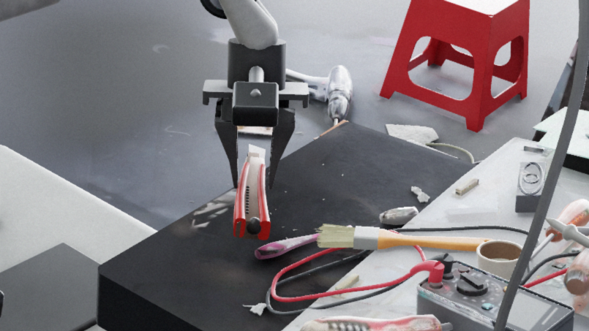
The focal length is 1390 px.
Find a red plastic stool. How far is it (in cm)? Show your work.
Location: (506, 17)
Opposite edges: (390, 62), (527, 67)
Size in pixels = √((527 − 390)² + (67 − 62)²) = 137 px
Real size ≈ 27.1 cm
Distance = focal length × real size / size in pixels = 1390 × 27.1 / 137 = 275.0 cm
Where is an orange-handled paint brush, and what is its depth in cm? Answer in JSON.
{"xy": [329, 234], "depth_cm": 137.7}
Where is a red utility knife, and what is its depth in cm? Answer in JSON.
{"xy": [248, 202], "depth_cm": 135.7}
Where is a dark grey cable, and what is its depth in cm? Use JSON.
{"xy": [521, 263], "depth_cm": 80.1}
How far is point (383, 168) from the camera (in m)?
1.578
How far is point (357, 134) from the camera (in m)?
1.644
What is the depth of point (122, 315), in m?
1.344
